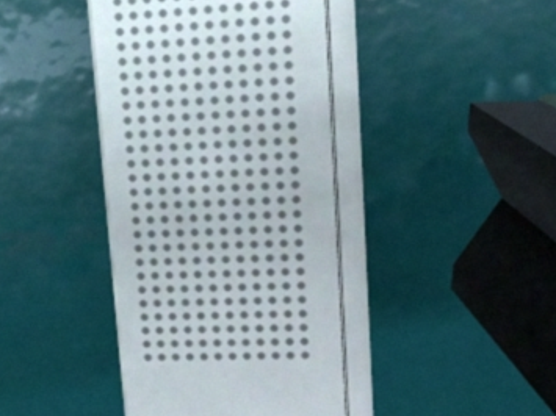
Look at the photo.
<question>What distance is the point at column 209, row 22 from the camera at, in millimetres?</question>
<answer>Its depth is about 164 mm.</answer>
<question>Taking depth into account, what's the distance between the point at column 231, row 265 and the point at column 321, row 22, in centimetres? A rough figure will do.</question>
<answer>It comes to 5 cm.</answer>
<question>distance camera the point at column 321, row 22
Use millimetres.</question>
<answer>163 mm.</answer>
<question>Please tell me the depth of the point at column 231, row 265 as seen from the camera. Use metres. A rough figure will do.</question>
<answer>The point at column 231, row 265 sits about 0.18 m away.</answer>
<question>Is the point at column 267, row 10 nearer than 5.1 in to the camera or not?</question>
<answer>no</answer>
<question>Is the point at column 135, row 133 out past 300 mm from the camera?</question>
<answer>no</answer>
